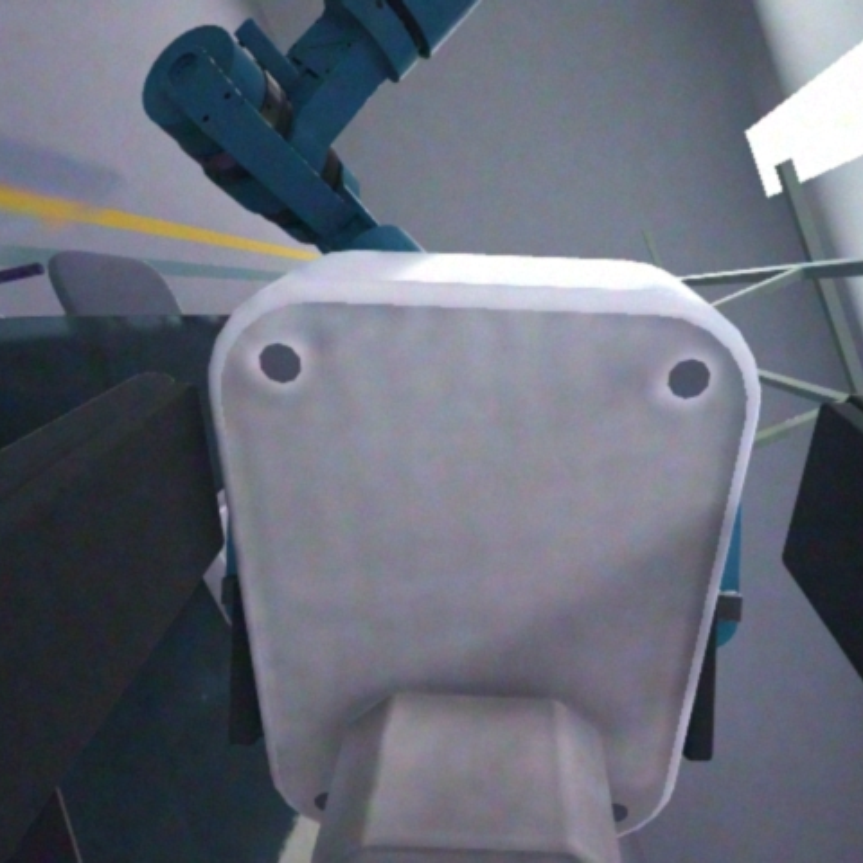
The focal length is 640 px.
The lateral correction needed for the point at (8, 376) is to the left.
Straight-line range from the fingertips to the point at (198, 827): 0.391 m.
Aligning the claw with the point at (139, 775) in the tool frame takes 0.189 m to the left and 0.264 m down.
The along-axis distance from the fingertips to the point at (8, 376) works out to 0.267 m.
From the viewpoint of this photo, the point at (139, 775) is 0.334 m away.
